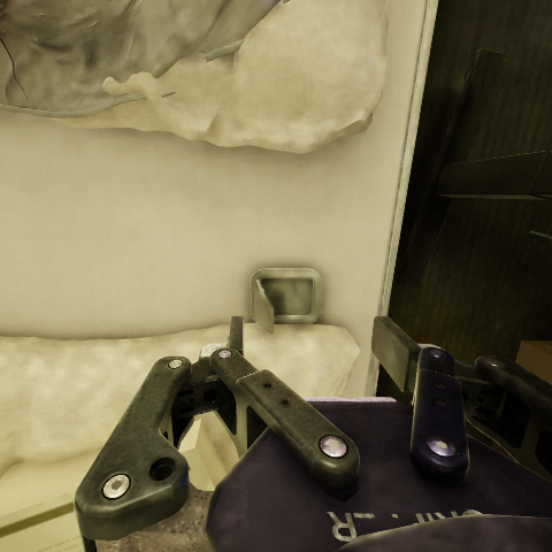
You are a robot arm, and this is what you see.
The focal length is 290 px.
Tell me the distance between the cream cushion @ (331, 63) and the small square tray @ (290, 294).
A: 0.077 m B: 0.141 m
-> B: 0.141 m
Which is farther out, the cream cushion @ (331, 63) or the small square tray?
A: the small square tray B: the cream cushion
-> A: the small square tray
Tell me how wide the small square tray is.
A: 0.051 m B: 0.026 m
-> A: 0.051 m
